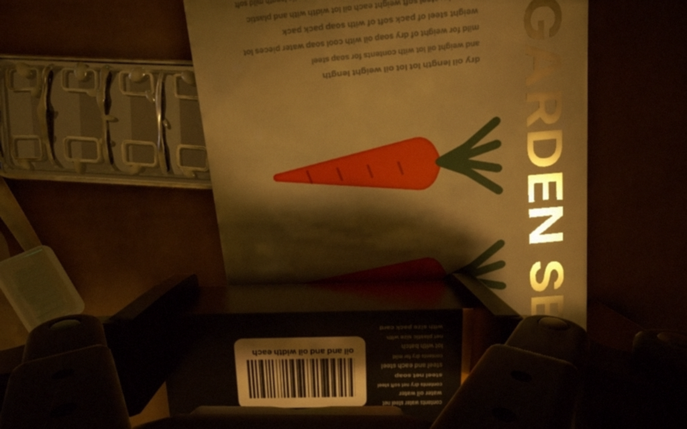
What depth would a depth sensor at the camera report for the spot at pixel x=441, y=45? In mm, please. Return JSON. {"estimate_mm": 104}
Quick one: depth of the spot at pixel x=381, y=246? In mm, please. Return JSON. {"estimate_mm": 114}
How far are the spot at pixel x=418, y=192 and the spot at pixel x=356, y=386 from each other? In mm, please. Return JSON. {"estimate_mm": 56}
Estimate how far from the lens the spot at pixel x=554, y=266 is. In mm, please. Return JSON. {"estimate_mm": 114}
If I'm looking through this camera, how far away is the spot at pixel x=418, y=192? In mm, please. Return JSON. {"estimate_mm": 111}
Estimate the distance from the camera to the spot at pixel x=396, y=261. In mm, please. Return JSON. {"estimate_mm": 114}
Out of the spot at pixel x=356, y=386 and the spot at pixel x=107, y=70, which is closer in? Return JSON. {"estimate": "spot at pixel x=356, y=386"}
